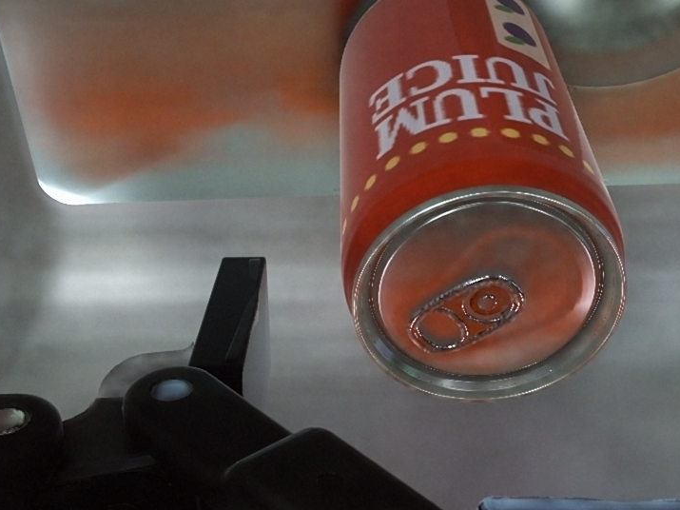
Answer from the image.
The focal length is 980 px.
**What is the distance between the camera and the red can at column 454, row 85?**
around 203mm

**what is distance of pixel column 165, row 387 to the camera**
around 116mm

**From the camera's point of view, is pixel column 212, row 355 more than 100mm away? Yes or no?**
yes

**How far away does pixel column 89, row 318 sit from the point where this was shot?**
around 306mm

